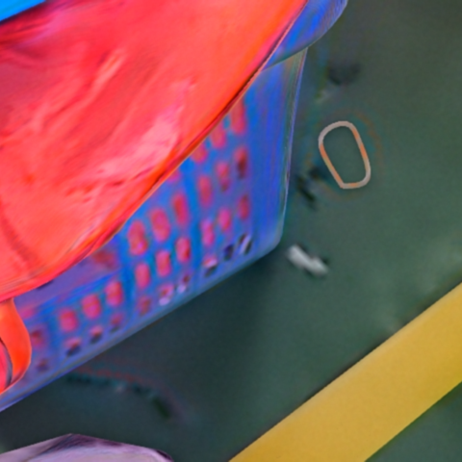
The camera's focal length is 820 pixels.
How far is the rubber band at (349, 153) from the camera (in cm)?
62.5
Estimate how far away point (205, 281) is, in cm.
52.7
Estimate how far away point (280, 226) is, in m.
0.539
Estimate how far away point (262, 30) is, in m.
0.325
